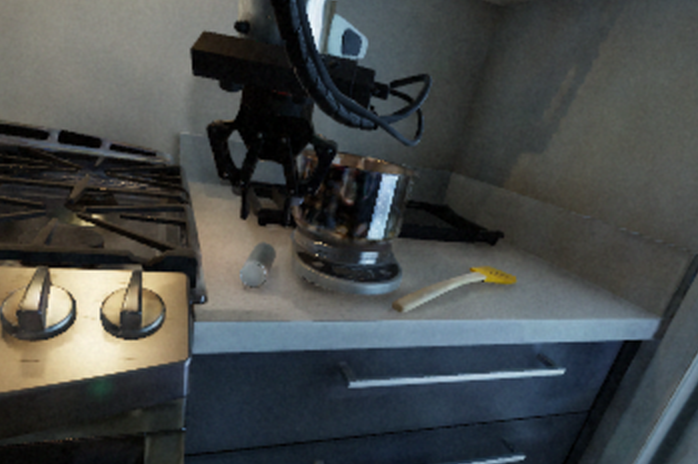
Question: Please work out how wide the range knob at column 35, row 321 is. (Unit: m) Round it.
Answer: The real width of the range knob at column 35, row 321 is roughly 0.05m.

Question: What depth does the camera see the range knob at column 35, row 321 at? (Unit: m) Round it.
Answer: From the lens, the range knob at column 35, row 321 is about 0.31m away.

